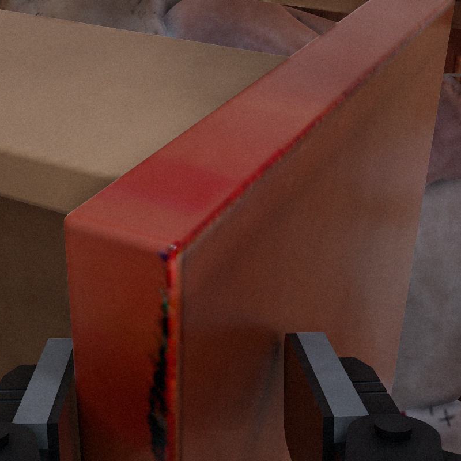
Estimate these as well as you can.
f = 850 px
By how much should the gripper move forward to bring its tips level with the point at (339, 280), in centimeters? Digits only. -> 3.5
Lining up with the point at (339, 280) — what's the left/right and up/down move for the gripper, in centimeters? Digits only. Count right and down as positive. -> (+3.4, -1.1)
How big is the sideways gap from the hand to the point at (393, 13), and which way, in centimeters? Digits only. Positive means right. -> +5.0
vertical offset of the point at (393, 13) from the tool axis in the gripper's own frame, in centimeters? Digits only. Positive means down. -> -6.8
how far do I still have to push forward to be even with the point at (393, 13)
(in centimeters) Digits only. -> 6.8
